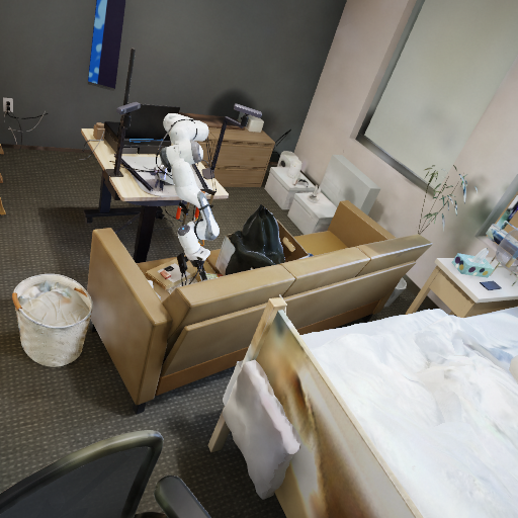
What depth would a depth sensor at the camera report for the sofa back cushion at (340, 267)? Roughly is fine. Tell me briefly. Roughly 2.4 metres from the viewpoint.
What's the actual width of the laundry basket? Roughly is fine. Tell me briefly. Probably around 0.4 metres.
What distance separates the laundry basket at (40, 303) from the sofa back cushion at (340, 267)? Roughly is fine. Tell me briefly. Roughly 1.5 metres.
